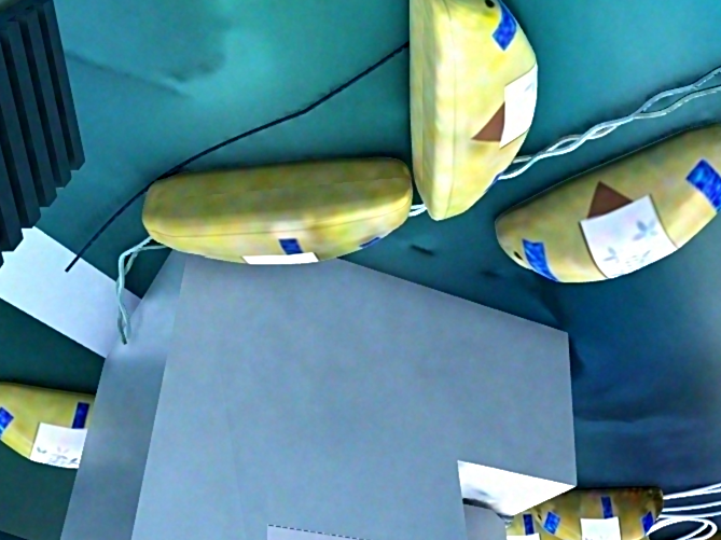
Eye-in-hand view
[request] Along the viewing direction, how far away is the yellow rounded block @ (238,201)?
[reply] roughly 27.0 centimeters
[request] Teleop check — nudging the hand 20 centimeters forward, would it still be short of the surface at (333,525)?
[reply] no
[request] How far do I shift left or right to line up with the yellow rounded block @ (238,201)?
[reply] left by 5.6 centimeters
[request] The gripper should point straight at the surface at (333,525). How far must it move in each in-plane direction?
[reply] left by 2.3 centimeters, then down by 19.8 centimeters
